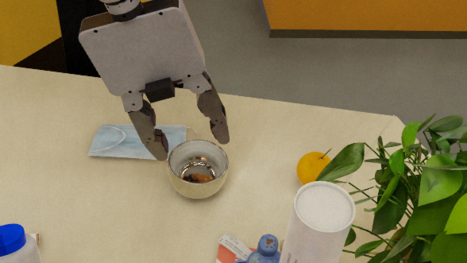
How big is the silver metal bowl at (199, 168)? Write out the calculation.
Actual size ≈ 10.8 cm
Opposite edges: (167, 169), (227, 169)
Apparent size = 227 - 167 = 60 px
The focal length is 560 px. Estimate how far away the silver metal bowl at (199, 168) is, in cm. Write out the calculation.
Distance = focal length * actual size / apparent size = 560 * 10.8 / 60 = 100.8 cm
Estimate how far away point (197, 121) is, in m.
1.197
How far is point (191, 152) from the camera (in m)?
1.084
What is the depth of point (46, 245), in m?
0.932
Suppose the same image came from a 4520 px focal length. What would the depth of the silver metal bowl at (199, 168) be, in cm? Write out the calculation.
Distance = focal length * actual size / apparent size = 4520 * 10.8 / 60 = 813.6 cm
